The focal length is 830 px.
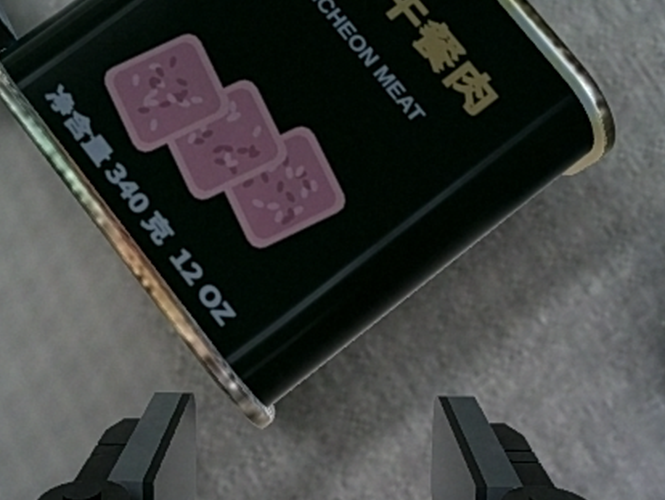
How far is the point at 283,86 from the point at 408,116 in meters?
0.03

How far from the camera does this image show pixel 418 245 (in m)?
0.16

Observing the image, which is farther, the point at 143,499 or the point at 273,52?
the point at 273,52

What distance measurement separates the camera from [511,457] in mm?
136

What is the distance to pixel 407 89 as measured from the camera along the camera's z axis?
160 mm

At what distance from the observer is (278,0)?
0.529 feet

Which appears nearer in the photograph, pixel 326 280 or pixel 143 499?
pixel 143 499

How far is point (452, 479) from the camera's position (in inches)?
5.35

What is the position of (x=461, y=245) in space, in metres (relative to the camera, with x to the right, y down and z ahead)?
(0.025, -0.001, 0.166)

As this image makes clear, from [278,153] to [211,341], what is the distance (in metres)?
0.04

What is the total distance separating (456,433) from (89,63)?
96mm

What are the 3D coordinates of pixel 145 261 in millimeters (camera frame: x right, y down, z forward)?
(-35, 2, 153)

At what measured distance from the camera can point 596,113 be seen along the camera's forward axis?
162 mm

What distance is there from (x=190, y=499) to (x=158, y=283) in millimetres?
39

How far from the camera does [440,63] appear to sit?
161mm

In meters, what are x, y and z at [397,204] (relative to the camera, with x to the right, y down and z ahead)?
(0.012, -0.009, 0.158)

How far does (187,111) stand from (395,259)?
0.160 ft

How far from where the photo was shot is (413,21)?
0.16m

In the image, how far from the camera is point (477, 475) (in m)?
0.12

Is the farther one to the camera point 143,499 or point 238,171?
point 238,171

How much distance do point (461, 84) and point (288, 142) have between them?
35 mm
